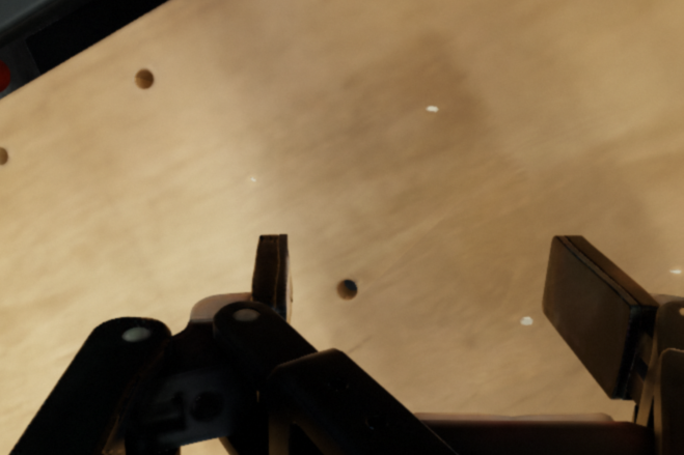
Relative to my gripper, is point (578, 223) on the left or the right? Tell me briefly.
Hmm, right.
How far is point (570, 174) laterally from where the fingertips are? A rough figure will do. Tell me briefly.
It comes to 9 cm to the right.
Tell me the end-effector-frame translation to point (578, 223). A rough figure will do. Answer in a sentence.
It's 9 cm to the right, 3 cm down and 10 cm forward in the gripper's frame.
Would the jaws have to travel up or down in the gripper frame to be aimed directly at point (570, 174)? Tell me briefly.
Move the gripper down.
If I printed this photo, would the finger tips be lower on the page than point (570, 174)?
Yes.
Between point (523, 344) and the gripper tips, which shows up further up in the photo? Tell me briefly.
The gripper tips are further up in the photo.
